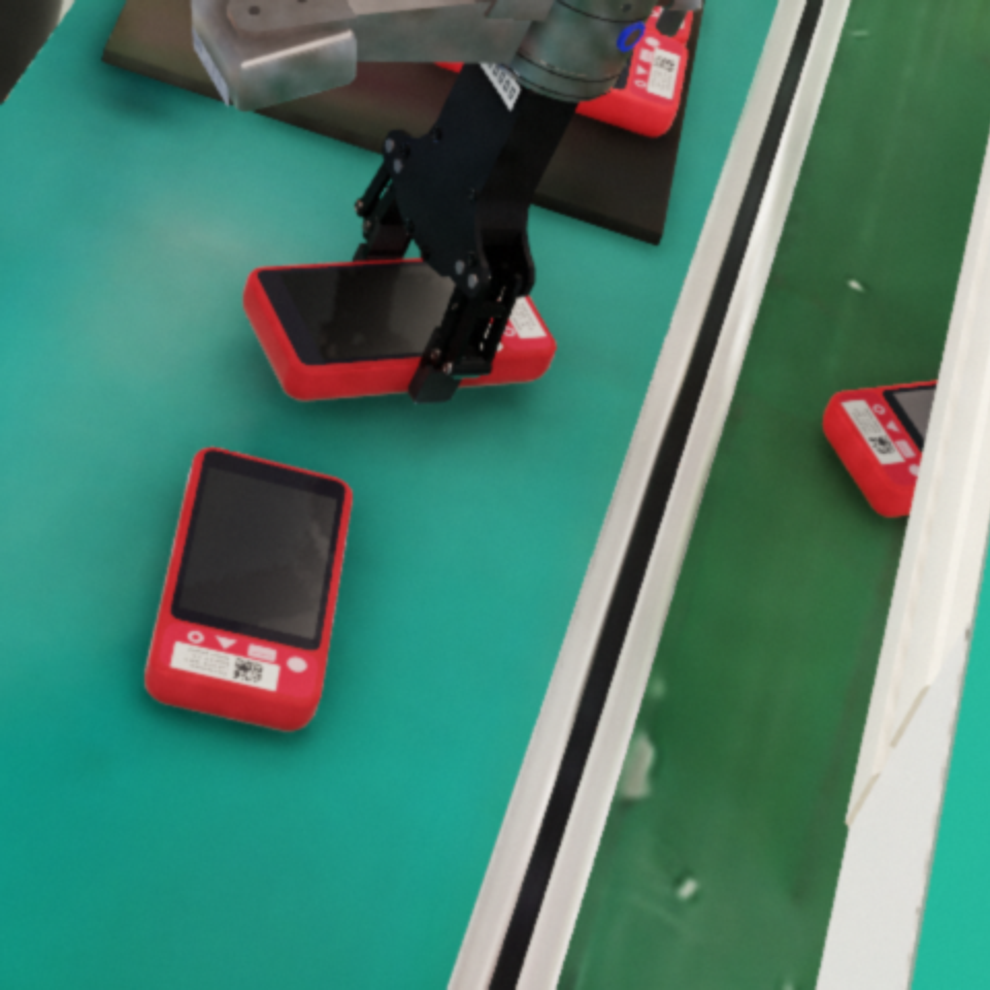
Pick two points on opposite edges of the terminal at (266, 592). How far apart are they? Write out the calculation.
Actual size ~ 6.2 cm
Edges: (167, 571), (334, 608)
Size in the image = sqrt((334 - 167)**2 + (608 - 571)**2) = 171 px
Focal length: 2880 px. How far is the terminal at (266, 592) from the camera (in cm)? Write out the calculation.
Distance from the camera = focal length * actual size / size in the image = 2880 * 6.2 / 171 = 104.4 cm
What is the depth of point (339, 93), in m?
1.310
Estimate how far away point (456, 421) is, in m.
1.195
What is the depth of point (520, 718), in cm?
109.1
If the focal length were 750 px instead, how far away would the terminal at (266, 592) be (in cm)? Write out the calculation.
Distance from the camera = focal length * actual size / size in the image = 750 * 6.2 / 171 = 27.2 cm
